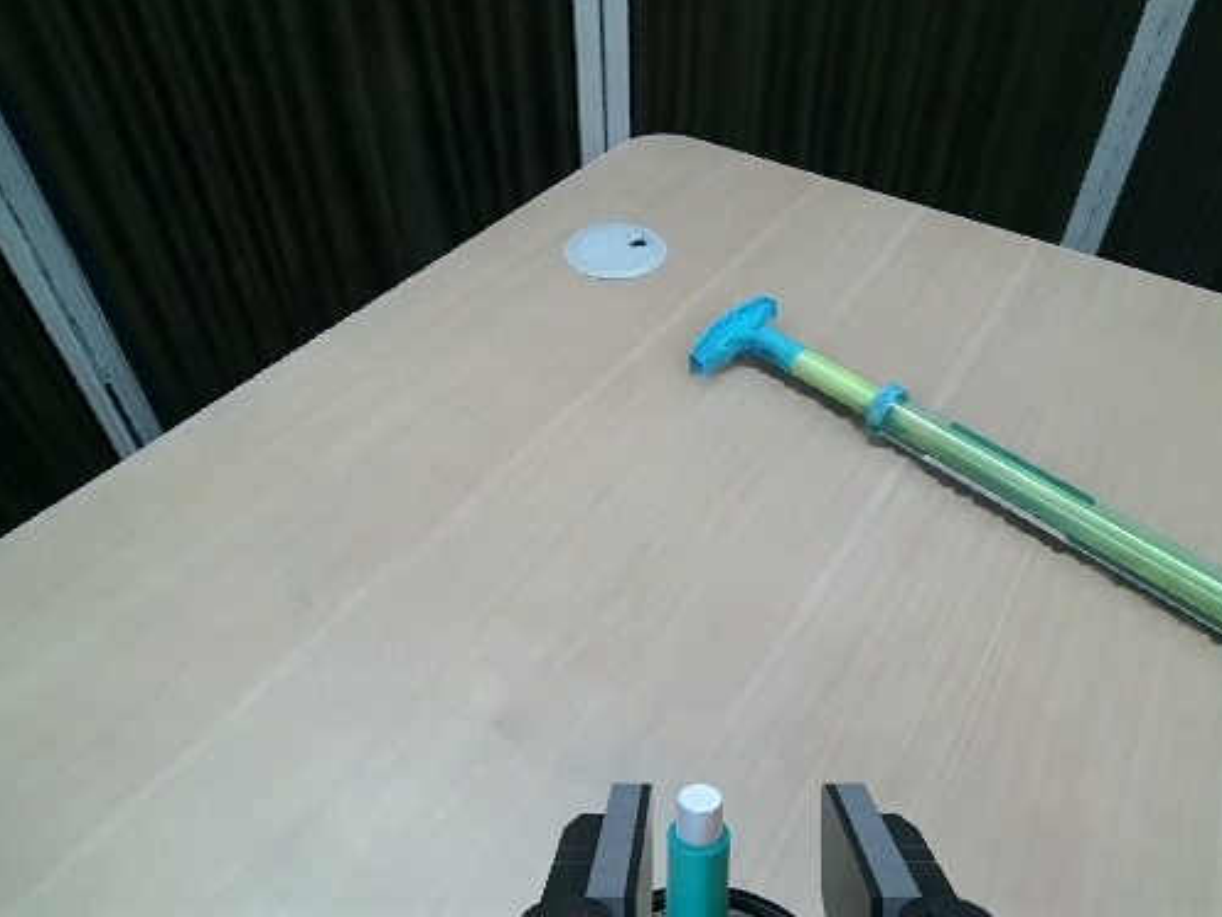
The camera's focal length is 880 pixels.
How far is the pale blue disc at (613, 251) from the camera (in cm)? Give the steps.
Physical size ≈ 7.0 cm
Edge pixels: (567, 251), (663, 251)
Apparent size = 663 - 567 = 96 px
Distance from the camera = focal length · physical size / apparent size = 880 · 7.0 / 96 = 64.2 cm
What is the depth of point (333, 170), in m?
0.79
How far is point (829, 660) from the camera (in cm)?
40.0
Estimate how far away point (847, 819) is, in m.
0.14
